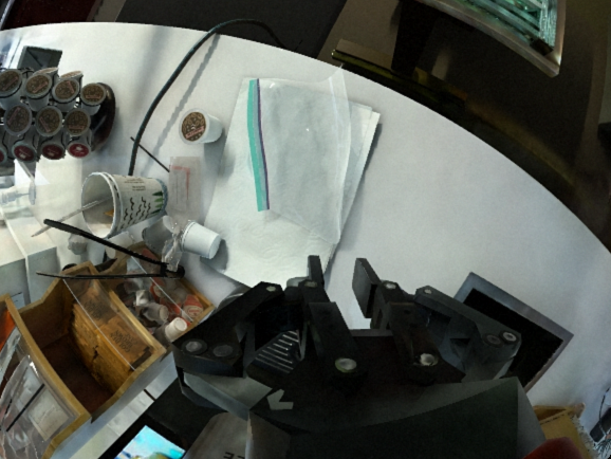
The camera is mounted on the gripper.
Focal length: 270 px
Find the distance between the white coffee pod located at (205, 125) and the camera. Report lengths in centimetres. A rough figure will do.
approximately 30 centimetres
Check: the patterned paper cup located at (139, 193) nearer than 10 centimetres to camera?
no
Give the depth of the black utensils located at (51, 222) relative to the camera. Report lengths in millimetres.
approximately 219 millimetres
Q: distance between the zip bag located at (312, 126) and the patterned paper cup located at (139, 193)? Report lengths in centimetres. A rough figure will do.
approximately 25 centimetres
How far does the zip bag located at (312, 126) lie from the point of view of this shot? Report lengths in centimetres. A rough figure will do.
approximately 31 centimetres
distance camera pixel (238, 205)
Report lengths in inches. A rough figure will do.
approximately 14 inches
